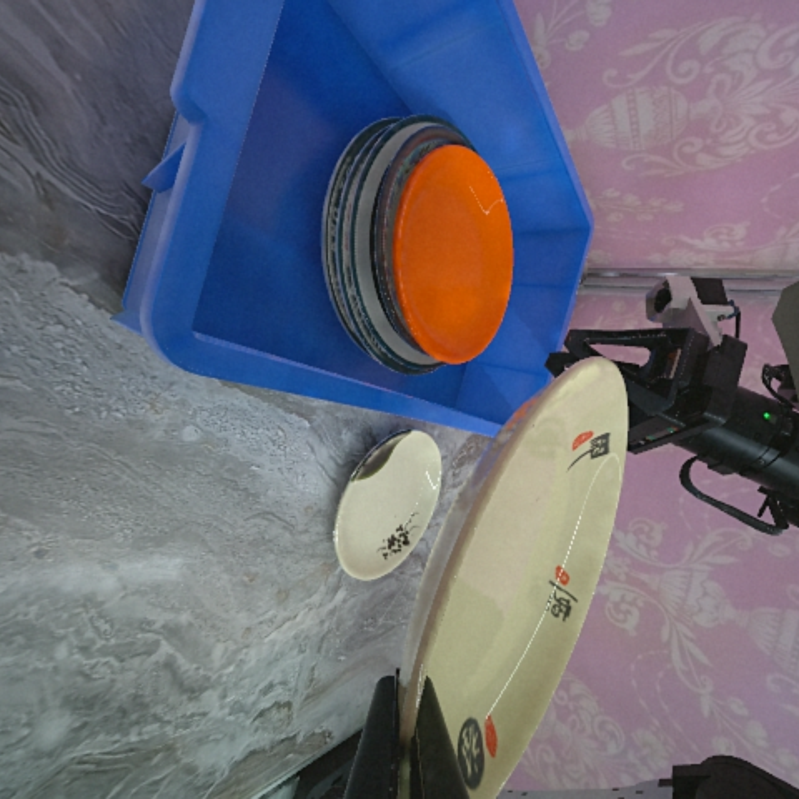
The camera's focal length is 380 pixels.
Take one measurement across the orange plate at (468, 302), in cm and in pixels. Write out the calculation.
Physical size ≈ 14.9 cm
Edges: (452, 145), (452, 364)
Size in the image = 364 - 145 = 219 px
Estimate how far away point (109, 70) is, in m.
0.17
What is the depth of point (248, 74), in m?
0.12
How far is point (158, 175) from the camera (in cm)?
15.9
